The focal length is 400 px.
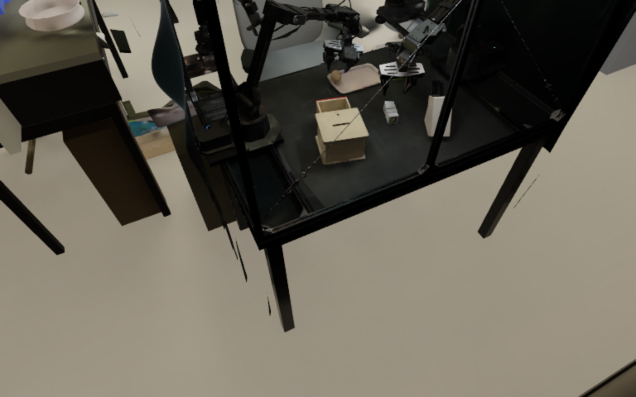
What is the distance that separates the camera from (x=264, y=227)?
1151 mm

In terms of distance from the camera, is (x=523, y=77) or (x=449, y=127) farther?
(x=523, y=77)

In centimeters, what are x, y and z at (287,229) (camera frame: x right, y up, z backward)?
(-9.1, -9.3, -118.7)

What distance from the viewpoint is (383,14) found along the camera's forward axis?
77.56 inches

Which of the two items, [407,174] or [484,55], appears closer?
[407,174]

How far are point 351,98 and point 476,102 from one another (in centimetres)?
49.1

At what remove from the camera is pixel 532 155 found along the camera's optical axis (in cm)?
158.9

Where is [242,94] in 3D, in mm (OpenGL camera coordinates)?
(-255, 350, -1333)

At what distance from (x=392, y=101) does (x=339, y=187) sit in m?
0.50

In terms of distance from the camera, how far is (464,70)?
1620mm

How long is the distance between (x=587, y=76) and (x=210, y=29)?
129.8 centimetres

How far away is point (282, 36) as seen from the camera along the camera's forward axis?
49.55 inches

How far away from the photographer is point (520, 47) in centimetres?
155.9

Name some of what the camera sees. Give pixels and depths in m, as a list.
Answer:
- wooden drawer box (353,147): 1.326 m

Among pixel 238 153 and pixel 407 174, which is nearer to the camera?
pixel 238 153

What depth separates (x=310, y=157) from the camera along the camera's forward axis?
1383mm

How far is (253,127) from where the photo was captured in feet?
4.39

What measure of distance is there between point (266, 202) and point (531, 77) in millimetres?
1146
